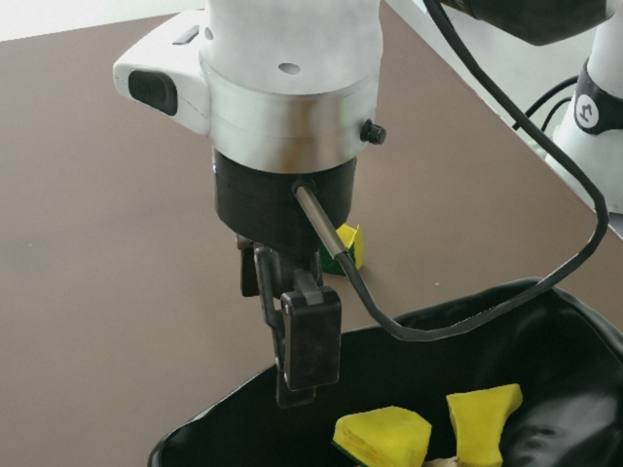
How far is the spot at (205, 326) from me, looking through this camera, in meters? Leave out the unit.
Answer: 0.900
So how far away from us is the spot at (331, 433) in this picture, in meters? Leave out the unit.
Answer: 0.749
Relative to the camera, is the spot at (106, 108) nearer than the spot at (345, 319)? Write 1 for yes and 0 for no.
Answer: 0
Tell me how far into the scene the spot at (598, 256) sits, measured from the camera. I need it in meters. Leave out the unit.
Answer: 1.008
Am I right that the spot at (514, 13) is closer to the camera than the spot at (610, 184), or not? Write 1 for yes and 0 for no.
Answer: 1
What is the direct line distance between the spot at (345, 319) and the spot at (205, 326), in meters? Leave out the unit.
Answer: 0.119
